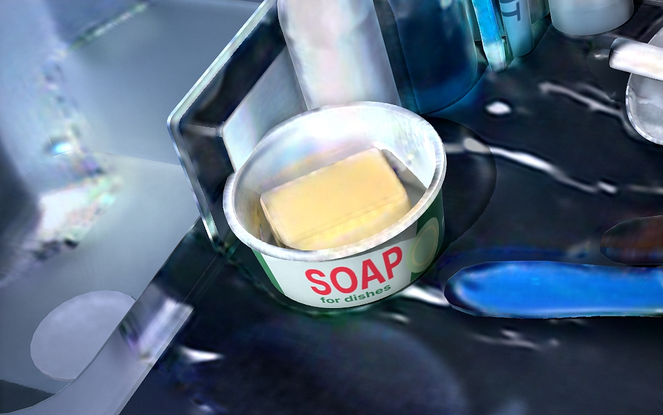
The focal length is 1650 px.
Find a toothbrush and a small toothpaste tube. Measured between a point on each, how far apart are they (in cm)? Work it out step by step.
Toothbrush: at (486, 28), depth ≈ 97.7 cm
Small toothpaste tube: at (510, 13), depth ≈ 98.1 cm
Offset across the image ≈ 1.7 cm
Depth offset = 98.1 - 97.7 = 0.4 cm
Distance = sqrt(offset across the image^2 + depth offset^2) = sqrt(1.7^2 + 0.4^2) = 1.7 cm
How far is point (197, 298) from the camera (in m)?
0.915
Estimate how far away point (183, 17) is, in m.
1.155
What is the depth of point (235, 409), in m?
0.848
